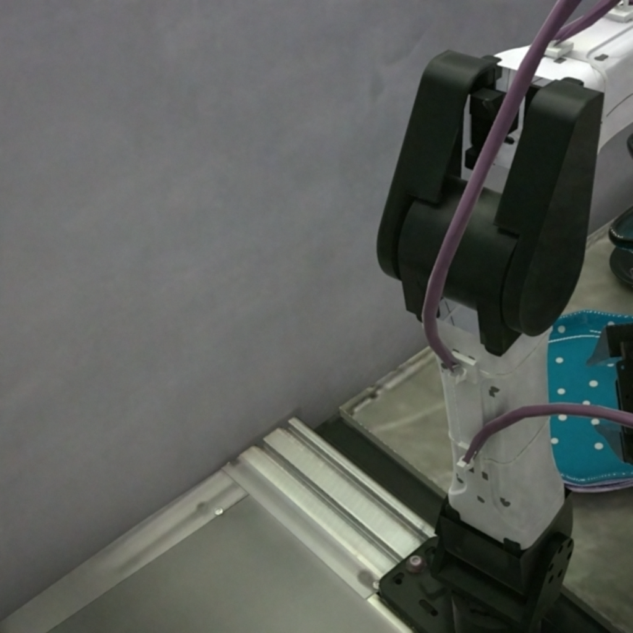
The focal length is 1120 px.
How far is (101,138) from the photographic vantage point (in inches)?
29.26

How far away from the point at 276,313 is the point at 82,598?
11.21 inches

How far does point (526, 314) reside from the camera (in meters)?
0.562

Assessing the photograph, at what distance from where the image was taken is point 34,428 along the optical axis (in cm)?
83.5

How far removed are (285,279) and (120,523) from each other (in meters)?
0.252

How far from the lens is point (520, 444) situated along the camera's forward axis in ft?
2.202

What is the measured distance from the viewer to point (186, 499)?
0.988m

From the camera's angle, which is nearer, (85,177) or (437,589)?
(85,177)

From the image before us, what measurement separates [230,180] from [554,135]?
14.02 inches

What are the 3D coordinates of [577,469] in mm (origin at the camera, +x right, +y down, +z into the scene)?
(218, 128, 939)

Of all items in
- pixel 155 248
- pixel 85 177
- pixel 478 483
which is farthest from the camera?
pixel 155 248

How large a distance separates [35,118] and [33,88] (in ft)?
0.067

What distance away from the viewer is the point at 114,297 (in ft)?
2.698

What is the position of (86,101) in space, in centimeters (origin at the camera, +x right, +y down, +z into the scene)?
(-14.8, -13.8, 72.1)

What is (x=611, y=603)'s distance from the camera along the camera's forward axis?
2.828ft

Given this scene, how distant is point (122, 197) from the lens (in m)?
0.780

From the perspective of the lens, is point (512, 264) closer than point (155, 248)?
Yes

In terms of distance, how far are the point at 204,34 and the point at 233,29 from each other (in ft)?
0.080

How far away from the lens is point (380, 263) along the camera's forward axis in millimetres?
607

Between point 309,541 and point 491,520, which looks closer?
point 491,520

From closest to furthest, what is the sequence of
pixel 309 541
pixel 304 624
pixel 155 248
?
1. pixel 155 248
2. pixel 304 624
3. pixel 309 541

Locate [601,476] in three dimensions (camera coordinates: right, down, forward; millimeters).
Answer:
(230, 130, 908)

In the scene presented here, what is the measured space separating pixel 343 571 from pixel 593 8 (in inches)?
20.28
